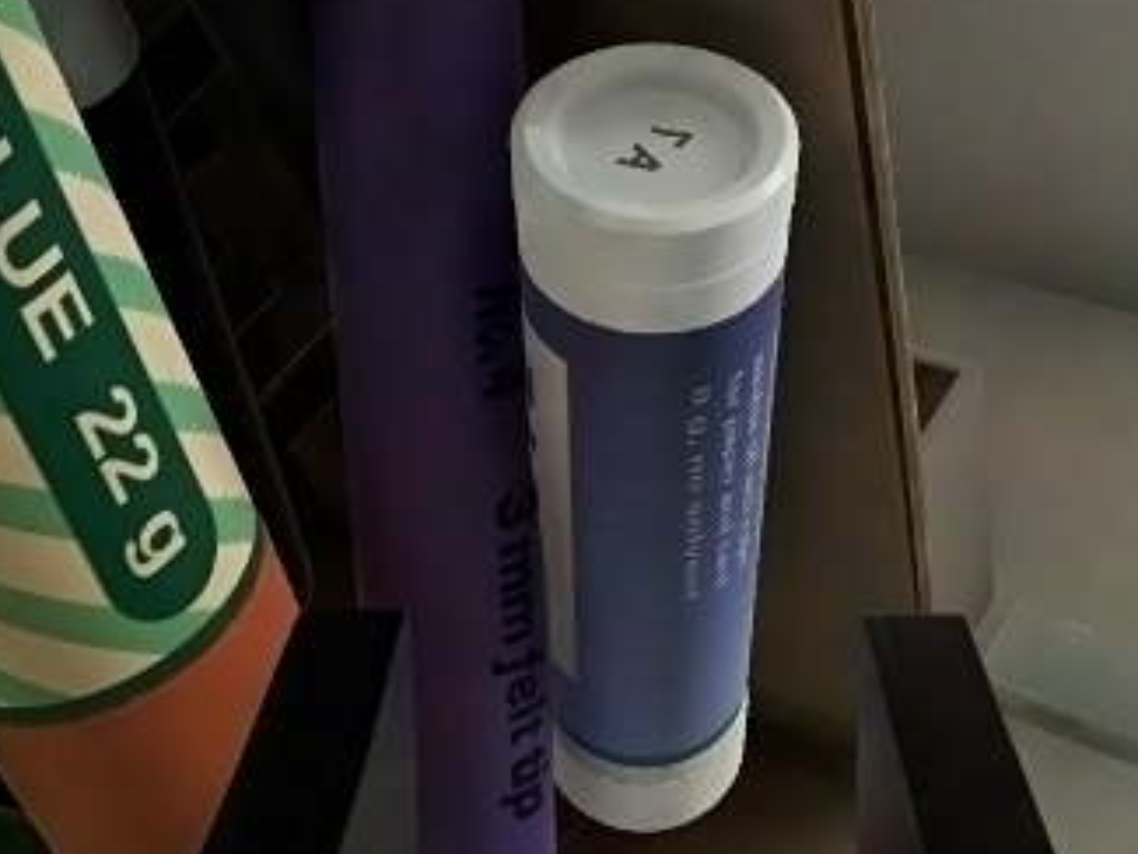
- What's the minimum gripper opening that fits around the blue glue stick near [656, 645]? (Unit: centimeters) A rough figure will do. Write numbers in words.
- Two centimetres.
